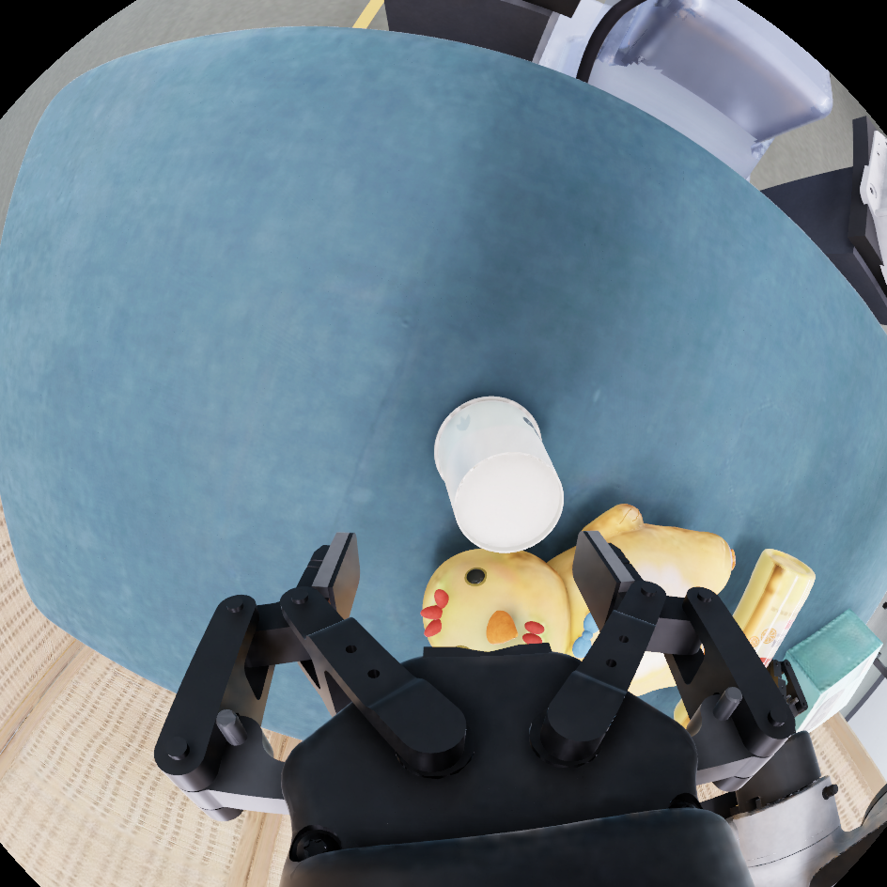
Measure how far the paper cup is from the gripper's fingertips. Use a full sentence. The straight-line distance between the gripper tips and the paper cup is 3.8 cm.
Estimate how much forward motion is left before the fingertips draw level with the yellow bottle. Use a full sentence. Counting only the direction the gripper points, the yellow bottle is ahead of the jaw tips by 3.4 cm.
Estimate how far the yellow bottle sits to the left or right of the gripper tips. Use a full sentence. The arm's lateral step to align the jaws with the yellow bottle is 25.9 cm to the right.
